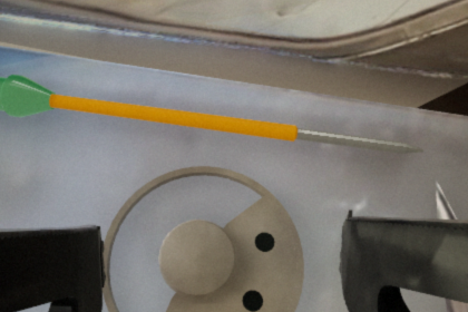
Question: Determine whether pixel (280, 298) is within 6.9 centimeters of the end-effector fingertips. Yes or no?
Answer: no

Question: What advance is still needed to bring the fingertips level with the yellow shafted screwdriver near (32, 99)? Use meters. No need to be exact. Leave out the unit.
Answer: 0.12

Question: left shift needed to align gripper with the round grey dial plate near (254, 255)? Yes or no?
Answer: no

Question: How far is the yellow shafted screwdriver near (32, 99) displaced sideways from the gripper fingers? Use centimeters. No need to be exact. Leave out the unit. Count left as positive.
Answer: 9

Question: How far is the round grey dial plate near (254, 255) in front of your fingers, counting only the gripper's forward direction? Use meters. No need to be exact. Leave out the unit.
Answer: 0.09

